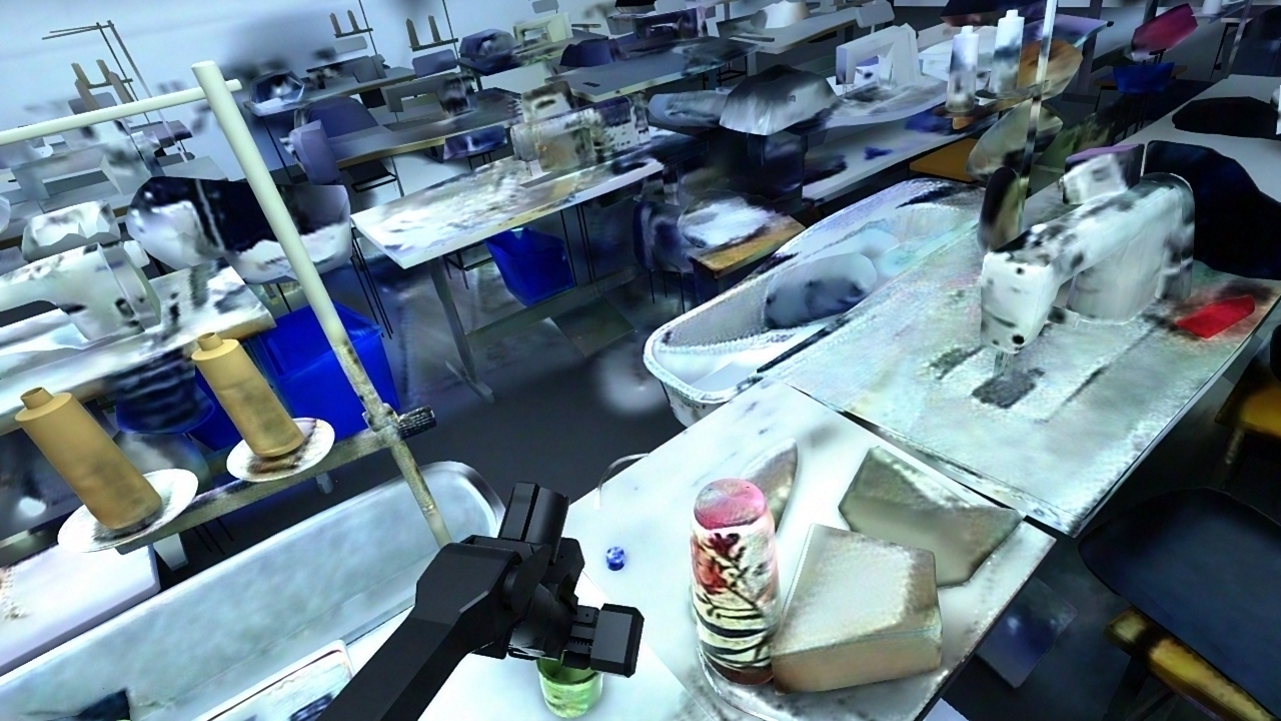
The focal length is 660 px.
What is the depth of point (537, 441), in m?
2.258
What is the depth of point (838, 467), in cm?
98.3
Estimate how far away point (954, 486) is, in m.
0.923
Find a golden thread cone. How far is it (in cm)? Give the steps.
Pixel: (239, 383)
Opposite edges: (202, 335), (285, 453)
Size in pixels = sqrt((285 - 202)^2 + (453 - 335)^2) = 144 px
Physical size ≈ 13.1 cm
Distance = focal length * physical size / size in pixels = 660 * 13.1 / 144 = 60.0 cm
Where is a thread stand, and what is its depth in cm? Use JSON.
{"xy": [250, 473], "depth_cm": 63.3}
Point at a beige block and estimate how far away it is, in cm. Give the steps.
Pixel: (840, 625)
Opposite edges: (844, 529), (860, 684)
Size in pixels = sqrt((860 - 844)^2 + (684 - 529)^2) = 156 px
Physical size ≈ 17.1 cm
Distance = focal length * physical size / size in pixels = 660 * 17.1 / 156 = 72.3 cm
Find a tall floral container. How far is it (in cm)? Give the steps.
Pixel: (718, 591)
Opposite edges: (690, 586), (779, 578)
Size in pixels = sqrt((779 - 690)^2 + (586 - 578)^2) = 89 px
Physical size ≈ 9.0 cm
Distance = focal length * physical size / size in pixels = 660 * 9.0 / 89 = 66.7 cm
